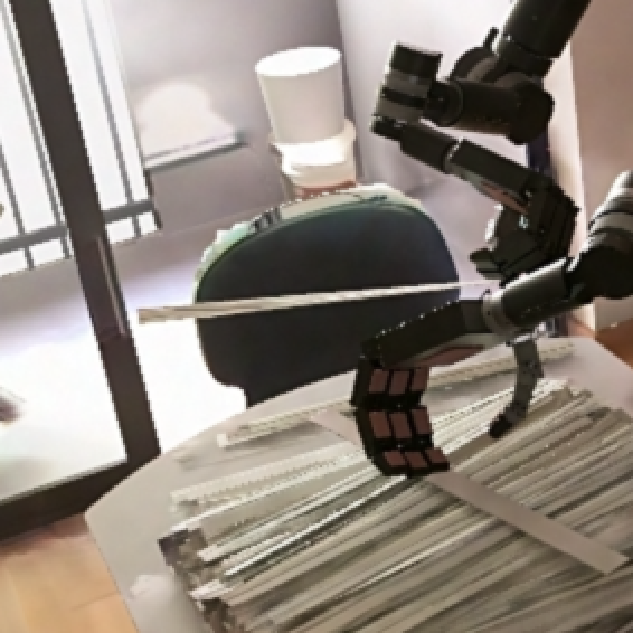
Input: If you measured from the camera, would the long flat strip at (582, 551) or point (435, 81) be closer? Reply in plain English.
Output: Looking at the long flat strip at (582, 551) and point (435, 81), the camera sits closer to the long flat strip at (582, 551).
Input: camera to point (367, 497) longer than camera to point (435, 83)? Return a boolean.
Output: false
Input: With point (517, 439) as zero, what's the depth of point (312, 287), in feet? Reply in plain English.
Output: Behind point (517, 439), at a greater camera distance, sits point (312, 287), by 2.9 ft.
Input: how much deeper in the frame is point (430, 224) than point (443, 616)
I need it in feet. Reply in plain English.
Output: Taking point (443, 616) as the reference, point (430, 224) is farther away by 3.7 ft.
